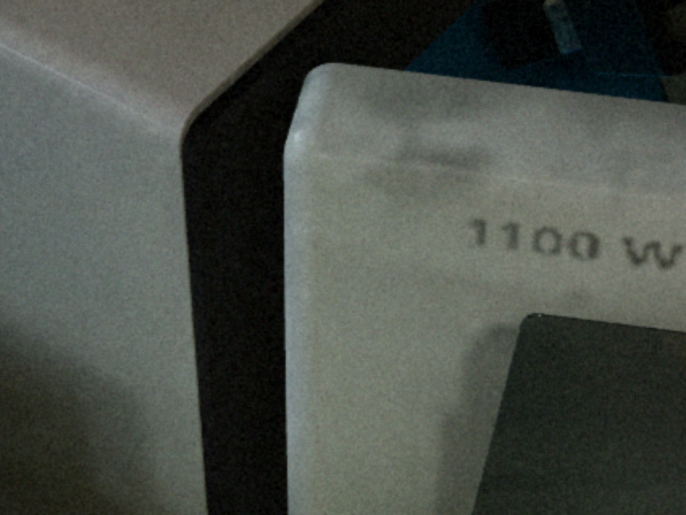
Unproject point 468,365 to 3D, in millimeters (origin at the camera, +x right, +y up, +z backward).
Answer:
(24, -21, -505)

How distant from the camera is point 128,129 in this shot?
49.3 cm

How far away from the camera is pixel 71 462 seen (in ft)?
1.909

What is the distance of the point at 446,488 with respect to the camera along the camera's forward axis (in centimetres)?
52.9

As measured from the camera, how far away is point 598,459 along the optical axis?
51.4cm

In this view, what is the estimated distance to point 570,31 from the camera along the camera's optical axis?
768 millimetres

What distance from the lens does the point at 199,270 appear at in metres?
0.507

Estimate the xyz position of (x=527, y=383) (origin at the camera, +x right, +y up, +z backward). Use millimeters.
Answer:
(35, -24, -504)

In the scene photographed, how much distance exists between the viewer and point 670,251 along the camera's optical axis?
478 millimetres

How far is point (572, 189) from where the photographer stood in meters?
0.474

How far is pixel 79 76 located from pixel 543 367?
10.2cm

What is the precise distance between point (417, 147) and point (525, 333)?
44 mm

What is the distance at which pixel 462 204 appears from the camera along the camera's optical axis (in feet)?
1.576

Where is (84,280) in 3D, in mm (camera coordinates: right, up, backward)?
(-52, -5, -533)

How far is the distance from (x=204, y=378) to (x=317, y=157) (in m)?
0.068
